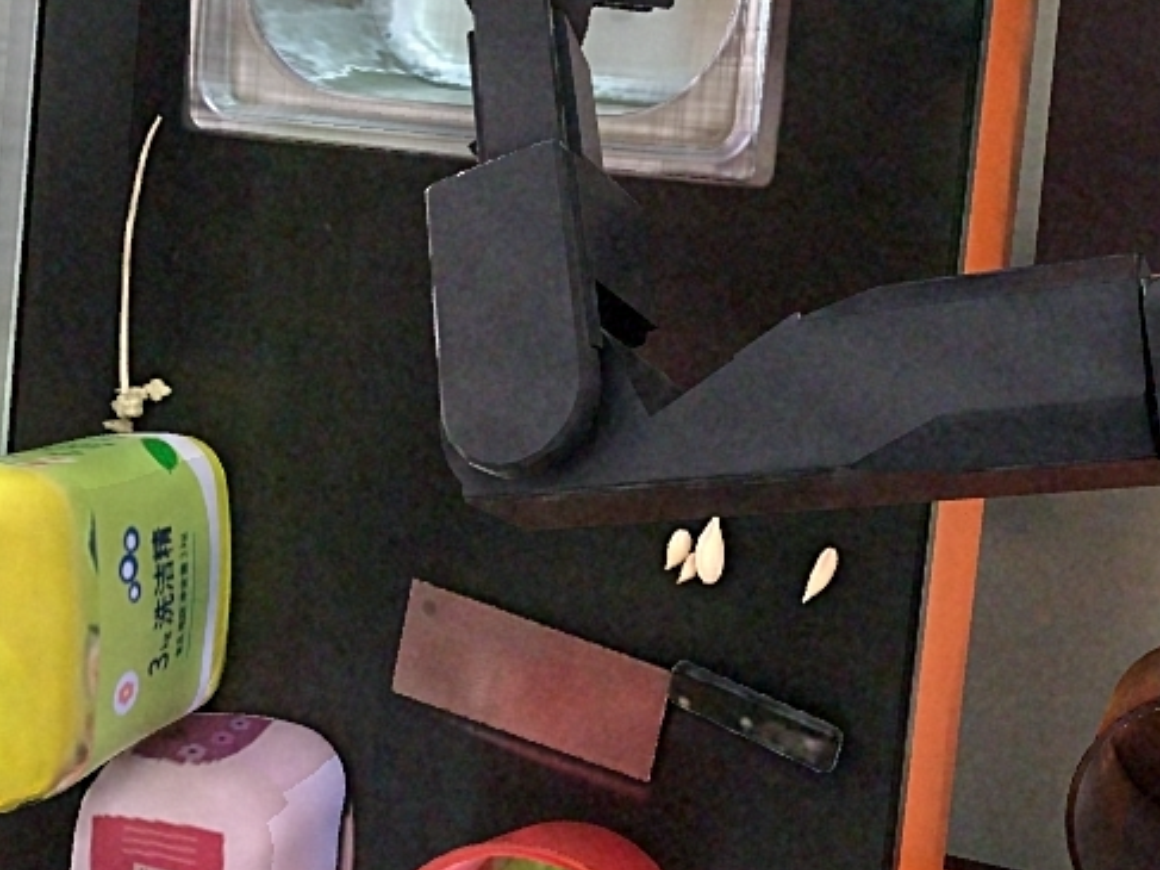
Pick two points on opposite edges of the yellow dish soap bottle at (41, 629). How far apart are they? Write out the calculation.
True size ≈ 20.1 cm
Edges: (12, 453), (68, 788)
Apparent size = √((68 − 12)² + (788 − 453)²) = 340 px
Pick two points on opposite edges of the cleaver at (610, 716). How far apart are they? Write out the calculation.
True size ≈ 7.6 cm
Edges: (596, 764), (629, 655)
Apparent size = √((629 − 596)² + (764 − 655)²) = 114 px
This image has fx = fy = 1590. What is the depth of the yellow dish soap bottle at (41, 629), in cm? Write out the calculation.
Depth = focal length × true size / apparent size = 1590 × 20.1 / 340 = 94.0 cm
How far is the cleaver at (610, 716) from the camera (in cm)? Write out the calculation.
Depth = focal length × true size / apparent size = 1590 × 7.6 / 114 = 106.0 cm
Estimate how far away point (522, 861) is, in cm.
103.5
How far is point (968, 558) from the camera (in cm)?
153.0
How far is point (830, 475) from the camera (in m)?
0.693
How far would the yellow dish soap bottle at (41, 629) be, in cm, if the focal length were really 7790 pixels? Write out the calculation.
Depth = focal length × true size / apparent size = 7790 × 20.1 / 340 = 460.5 cm
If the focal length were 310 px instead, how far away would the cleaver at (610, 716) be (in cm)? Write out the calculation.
Depth = focal length × true size / apparent size = 310 × 7.6 / 114 = 20.7 cm
